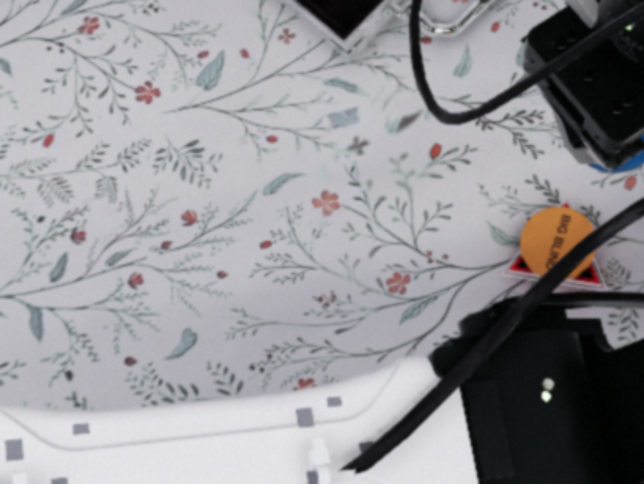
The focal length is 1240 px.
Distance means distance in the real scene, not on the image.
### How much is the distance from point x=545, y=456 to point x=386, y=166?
17.1 in or so.

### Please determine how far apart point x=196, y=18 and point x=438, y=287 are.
About 10.8 in apart.

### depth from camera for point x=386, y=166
Its depth is about 33.5 in.

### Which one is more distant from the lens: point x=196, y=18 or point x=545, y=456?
Probably point x=196, y=18.

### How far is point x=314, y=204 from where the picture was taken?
33.6 in from the camera.

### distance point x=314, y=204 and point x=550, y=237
Approximately 6.5 in.

